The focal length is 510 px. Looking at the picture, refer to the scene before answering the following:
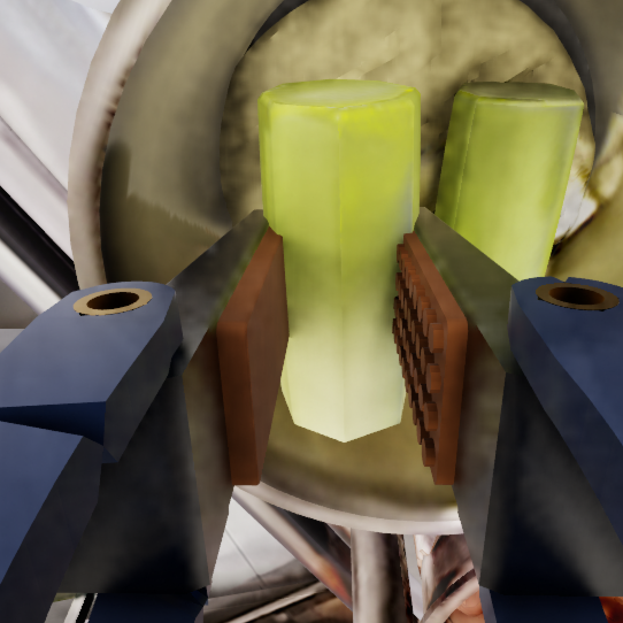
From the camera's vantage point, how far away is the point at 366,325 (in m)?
0.089

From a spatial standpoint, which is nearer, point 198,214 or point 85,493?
point 85,493

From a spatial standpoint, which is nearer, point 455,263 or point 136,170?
point 455,263

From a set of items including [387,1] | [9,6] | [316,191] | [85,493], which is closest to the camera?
[85,493]

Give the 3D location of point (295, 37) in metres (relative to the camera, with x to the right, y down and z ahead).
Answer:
(-0.004, -0.068, 0.127)

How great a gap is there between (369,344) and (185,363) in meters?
0.054

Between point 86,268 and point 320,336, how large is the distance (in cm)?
4.1

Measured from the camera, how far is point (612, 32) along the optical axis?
0.112 meters

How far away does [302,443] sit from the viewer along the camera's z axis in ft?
0.415

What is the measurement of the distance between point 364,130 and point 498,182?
52 millimetres

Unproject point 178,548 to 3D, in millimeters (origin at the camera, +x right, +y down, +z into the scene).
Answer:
(-12, 21, 45)

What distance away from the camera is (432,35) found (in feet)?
0.400

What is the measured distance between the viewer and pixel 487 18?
4.75 inches

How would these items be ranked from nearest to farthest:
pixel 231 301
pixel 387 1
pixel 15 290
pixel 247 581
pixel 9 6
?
pixel 231 301 < pixel 387 1 < pixel 9 6 < pixel 15 290 < pixel 247 581

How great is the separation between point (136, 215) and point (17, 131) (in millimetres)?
98

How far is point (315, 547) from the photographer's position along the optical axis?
0.271 metres

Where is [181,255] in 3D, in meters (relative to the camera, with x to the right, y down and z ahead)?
(-0.030, -0.013, 0.118)

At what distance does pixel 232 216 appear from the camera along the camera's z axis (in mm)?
151

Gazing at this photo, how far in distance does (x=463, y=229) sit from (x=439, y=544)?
99 millimetres

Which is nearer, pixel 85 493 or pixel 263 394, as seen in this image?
pixel 85 493

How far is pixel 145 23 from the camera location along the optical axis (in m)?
0.067

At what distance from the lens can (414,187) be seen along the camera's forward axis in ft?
0.265
